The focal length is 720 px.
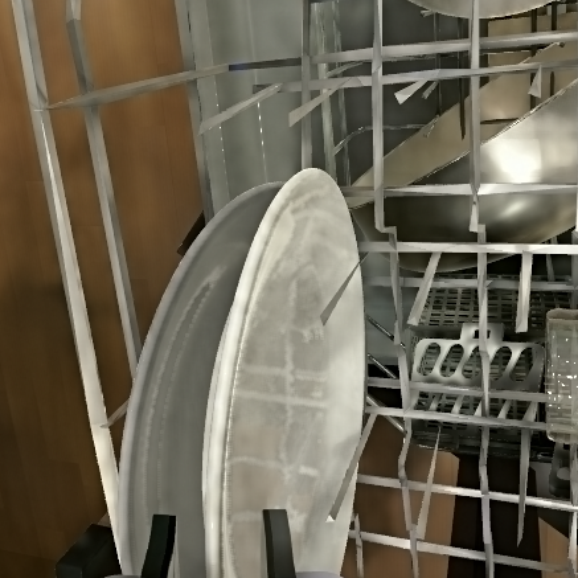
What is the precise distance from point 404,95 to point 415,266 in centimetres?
27.7

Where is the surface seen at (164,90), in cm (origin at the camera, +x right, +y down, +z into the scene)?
(-17.3, -27.7, 97.9)

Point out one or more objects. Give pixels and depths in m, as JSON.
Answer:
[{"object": "dishwasher rack", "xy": [82, 339], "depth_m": 0.249}]

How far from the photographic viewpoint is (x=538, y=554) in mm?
790

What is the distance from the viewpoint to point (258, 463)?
0.26 m

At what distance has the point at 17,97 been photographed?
104.9 cm

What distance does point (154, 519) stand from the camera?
0.660ft

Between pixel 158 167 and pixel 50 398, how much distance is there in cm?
48.7

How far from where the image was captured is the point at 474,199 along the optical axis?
0.31 m

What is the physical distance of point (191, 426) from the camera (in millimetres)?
267

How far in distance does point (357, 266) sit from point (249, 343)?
0.374 ft

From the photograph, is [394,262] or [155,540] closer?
[155,540]

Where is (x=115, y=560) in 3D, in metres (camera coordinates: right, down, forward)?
(-0.099, 0.154, 0.415)

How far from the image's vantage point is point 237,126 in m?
0.74

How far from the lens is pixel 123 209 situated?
3.505 feet

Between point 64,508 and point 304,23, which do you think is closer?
point 304,23

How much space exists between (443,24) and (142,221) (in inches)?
22.00
